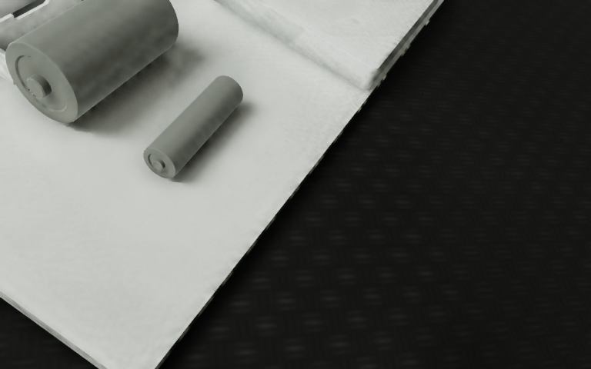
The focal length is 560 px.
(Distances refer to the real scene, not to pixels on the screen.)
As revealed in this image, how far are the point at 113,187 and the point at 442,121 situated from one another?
16.1 cm

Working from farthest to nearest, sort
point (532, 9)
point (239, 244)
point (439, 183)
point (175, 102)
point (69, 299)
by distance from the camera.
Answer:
point (532, 9), point (439, 183), point (175, 102), point (239, 244), point (69, 299)

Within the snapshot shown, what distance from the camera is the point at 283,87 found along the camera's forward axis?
250 millimetres

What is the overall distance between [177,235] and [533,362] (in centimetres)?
13.9

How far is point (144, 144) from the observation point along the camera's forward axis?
0.212 metres

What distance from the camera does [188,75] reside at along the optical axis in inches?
9.41

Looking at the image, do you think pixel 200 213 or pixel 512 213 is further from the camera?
pixel 512 213

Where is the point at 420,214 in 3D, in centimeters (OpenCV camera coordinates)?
(5.3, 1.3, 23.5)

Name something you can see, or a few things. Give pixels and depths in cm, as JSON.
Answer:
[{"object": "gray thick cylinder", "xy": [78, 48], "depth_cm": 19.0}, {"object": "gray thin rod", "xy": [165, 152], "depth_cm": 19.4}]

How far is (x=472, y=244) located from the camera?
233 millimetres

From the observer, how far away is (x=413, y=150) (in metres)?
0.258

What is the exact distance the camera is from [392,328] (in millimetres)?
200

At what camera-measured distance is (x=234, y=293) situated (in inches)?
7.57

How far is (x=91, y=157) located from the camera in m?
0.202

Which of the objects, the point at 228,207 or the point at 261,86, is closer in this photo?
the point at 228,207

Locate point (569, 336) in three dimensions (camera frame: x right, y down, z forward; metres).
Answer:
(0.108, 0.060, 0.218)

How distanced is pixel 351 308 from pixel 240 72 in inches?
4.55

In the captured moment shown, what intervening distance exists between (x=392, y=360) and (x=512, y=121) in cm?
15.7
